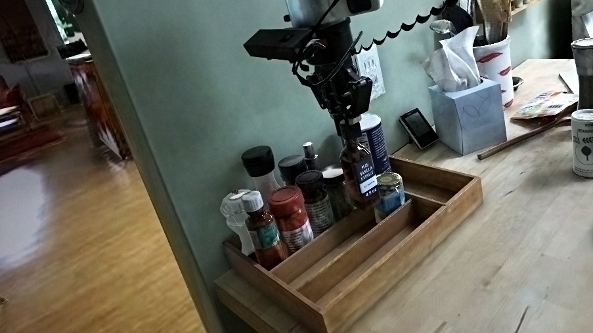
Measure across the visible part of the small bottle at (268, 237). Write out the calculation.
True size ≈ 3.9 cm
Endpoints: (252, 243), (277, 234)
Apparent size = √((277 − 252)² + (243 − 234)²) = 27 px
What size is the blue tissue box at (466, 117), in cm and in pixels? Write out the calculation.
True size ≈ 15.3 cm
Endpoints: (434, 123), (503, 111)
Apparent size = √((503 − 434)² + (123 − 111)²) = 70 px
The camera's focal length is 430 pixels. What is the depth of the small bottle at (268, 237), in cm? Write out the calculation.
Depth = focal length × true size / apparent size = 430 × 3.9 / 27 = 62.1 cm
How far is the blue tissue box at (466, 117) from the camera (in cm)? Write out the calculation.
Depth = focal length × true size / apparent size = 430 × 15.3 / 70 = 94.0 cm
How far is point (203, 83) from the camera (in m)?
0.669
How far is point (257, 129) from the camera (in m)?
0.745
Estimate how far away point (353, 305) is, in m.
0.554
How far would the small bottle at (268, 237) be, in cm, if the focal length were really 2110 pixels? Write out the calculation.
Depth = focal length × true size / apparent size = 2110 × 3.9 / 27 = 304.8 cm
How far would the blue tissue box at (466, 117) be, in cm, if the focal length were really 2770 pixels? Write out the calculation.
Depth = focal length × true size / apparent size = 2770 × 15.3 / 70 = 605.4 cm
